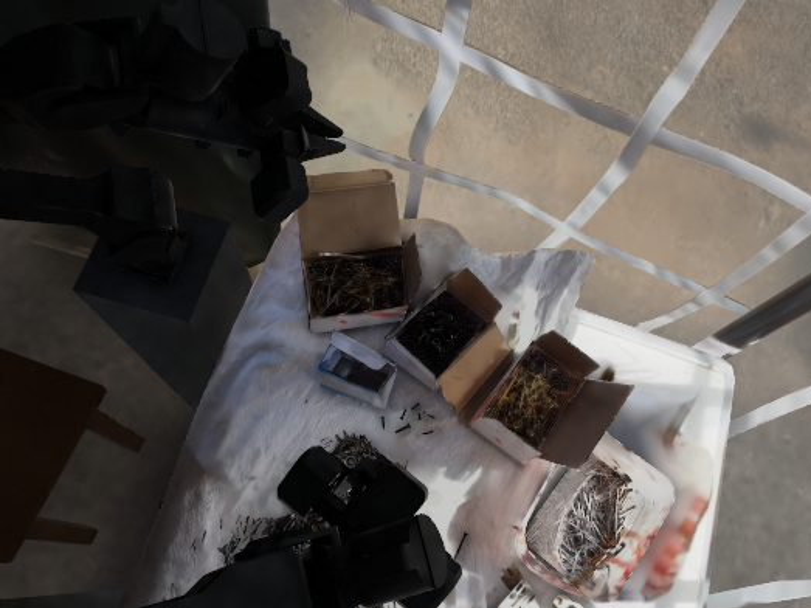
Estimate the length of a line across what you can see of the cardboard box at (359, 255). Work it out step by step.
Real size ≈ 18.5 cm
Edges: (349, 172), (368, 325)
Size in the image = √((368 - 349)² + (325 - 172)²) = 154 px
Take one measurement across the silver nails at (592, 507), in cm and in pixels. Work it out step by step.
Real size ≈ 13.8 cm
Edges: (551, 565), (617, 473)
Size in the image = √((617 - 551)² + (565 - 473)²) = 113 px
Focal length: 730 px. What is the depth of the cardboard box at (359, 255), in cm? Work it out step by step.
Depth = focal length · real size / size in the image = 730 · 18.5 / 154 = 87.7 cm
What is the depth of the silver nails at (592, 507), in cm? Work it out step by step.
Depth = focal length · real size / size in the image = 730 · 13.8 / 113 = 89.2 cm
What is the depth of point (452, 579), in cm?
66.7
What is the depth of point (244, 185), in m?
1.261
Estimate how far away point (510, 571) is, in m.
0.857
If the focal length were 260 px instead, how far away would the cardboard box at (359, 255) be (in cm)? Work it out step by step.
Depth = focal length · real size / size in the image = 260 · 18.5 / 154 = 31.2 cm
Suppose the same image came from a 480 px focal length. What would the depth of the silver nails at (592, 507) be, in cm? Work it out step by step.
Depth = focal length · real size / size in the image = 480 · 13.8 / 113 = 58.6 cm
